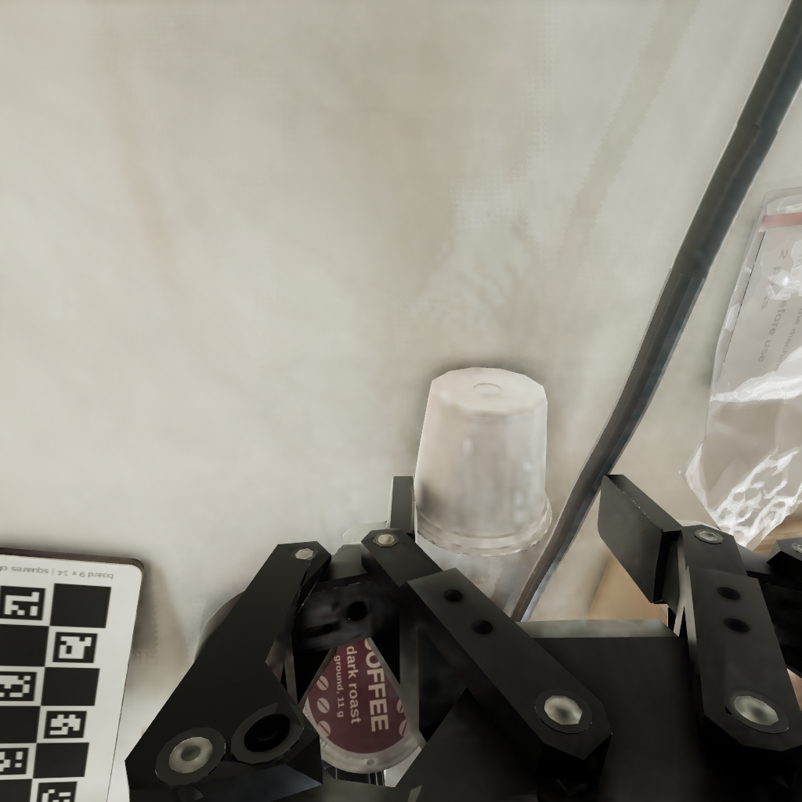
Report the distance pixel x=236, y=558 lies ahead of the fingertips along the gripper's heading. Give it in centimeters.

Approximately 3.3 centimeters

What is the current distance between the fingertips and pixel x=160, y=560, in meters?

Approximately 0.143 meters

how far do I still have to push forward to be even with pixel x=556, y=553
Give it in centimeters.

Approximately 2.9 centimeters

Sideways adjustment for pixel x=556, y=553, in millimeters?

31 millimeters to the right

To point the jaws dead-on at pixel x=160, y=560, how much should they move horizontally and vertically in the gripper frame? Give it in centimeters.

13.4 centimeters to the left, 4.1 centimeters down

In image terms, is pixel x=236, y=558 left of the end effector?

Yes

